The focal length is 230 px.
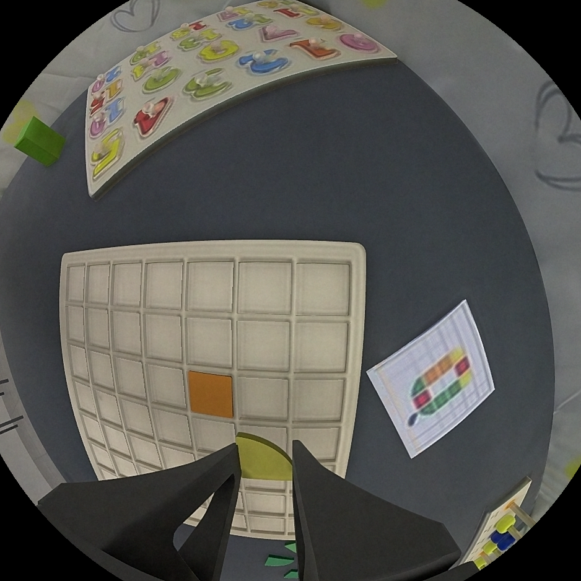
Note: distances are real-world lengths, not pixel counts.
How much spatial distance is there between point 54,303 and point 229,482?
202 mm

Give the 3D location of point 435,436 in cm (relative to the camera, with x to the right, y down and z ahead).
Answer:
(9.7, 9.8, 11.2)

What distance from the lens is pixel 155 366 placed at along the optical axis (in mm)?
113

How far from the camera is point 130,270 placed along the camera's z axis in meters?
0.116

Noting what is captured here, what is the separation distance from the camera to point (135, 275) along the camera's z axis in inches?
4.55

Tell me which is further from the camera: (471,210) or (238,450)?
(471,210)

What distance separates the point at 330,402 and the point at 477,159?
0.679 feet

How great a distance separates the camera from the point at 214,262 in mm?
114

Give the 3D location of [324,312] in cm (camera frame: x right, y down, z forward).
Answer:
(1.7, 1.1, 11.2)

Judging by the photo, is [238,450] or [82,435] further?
[82,435]

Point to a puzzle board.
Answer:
(249, 82)

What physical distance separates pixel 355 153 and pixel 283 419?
160 millimetres

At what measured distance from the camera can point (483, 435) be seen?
112 millimetres

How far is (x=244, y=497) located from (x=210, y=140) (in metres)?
0.236

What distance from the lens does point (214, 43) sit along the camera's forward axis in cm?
10.7

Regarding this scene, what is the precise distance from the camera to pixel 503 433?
0.110 m

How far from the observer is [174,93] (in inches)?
4.68
